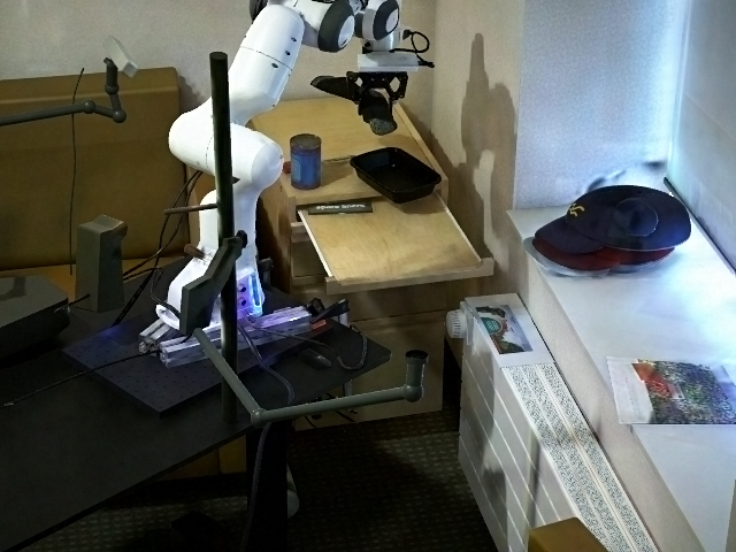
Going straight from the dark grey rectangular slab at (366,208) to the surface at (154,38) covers 0.76 m.
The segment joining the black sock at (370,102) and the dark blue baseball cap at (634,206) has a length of 0.72 m.
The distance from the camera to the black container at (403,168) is 4.34 m.
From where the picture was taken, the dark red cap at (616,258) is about 3.81 m away.
